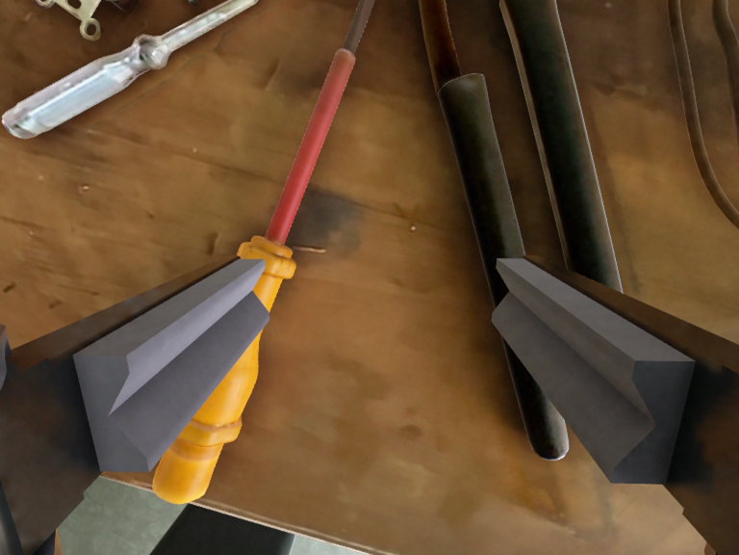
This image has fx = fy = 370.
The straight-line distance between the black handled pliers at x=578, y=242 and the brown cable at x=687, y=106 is 70 millimeters.
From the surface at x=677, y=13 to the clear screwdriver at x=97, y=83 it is 242 millimeters.
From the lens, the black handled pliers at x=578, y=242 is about 154 millimeters away.
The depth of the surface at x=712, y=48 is 160 millimeters.
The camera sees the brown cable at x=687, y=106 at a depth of 151 millimeters.
